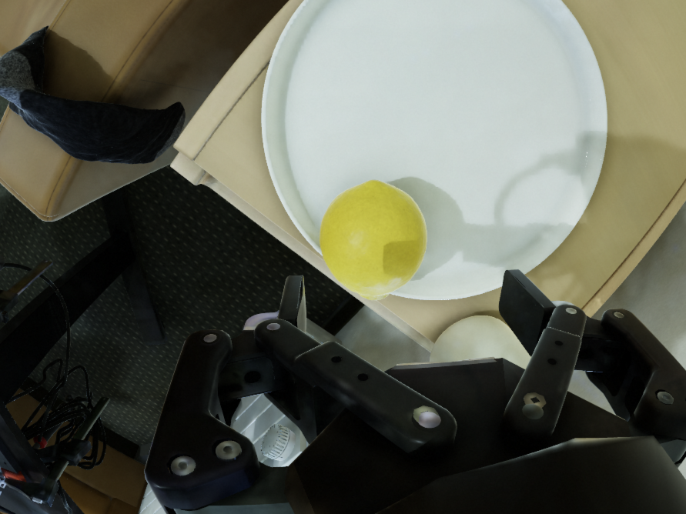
1. The sock seen at 16,72: less than 3 in from camera?
nope
2. Would the point at 145,118 be farther from the viewpoint than the yellow lemon seen at 367,221?
yep
3. Which is at a greater distance from the camera, the point at 264,485 or the point at 81,332? Reply in plain English.
Between the point at 264,485 and the point at 81,332, the object deeper in the scene is the point at 81,332.
4. Report the point-to-point distance between the yellow lemon seen at 367,221 and the sock seen at 16,72. No need to be exact. Reply in plain English.
A straight line from the yellow lemon seen at 367,221 to the sock seen at 16,72 would be 11 in long.
5. Give me the depth of the point at 583,283. No need to be exact. Reply in plain English.
From the viewpoint of this photo, the point at 583,283 is 13 in away.
6. distance from camera to the point at 105,90? No need to be exact. Reply in plain English.
The depth at the point at 105,90 is 10 in.
7. Can you tell me whether the point at 201,14 or the point at 444,17 is closer to the camera? Reply in plain English.
The nearer to the camera, of the point at 201,14 and the point at 444,17, is the point at 444,17.
